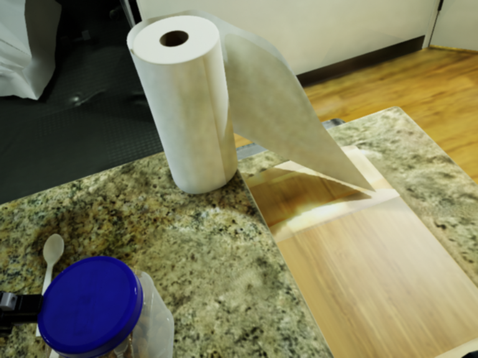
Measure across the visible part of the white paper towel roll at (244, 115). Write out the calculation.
Real span ≈ 26.6 cm
Edges: (169, 167), (298, 79)
Apparent span = √((298 − 169)² + (167 − 79)²) = 156 px
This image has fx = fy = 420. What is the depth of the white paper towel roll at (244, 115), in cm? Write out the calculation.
Distance from the camera = focal length × real span ÷ apparent span = 420 × 26.6 ÷ 156 = 71.6 cm
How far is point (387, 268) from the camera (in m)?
0.734
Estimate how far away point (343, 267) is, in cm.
74.4
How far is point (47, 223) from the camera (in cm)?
76.2
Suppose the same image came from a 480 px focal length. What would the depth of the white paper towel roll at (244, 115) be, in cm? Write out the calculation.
Distance from the camera = focal length × real span ÷ apparent span = 480 × 26.6 ÷ 156 = 81.8 cm
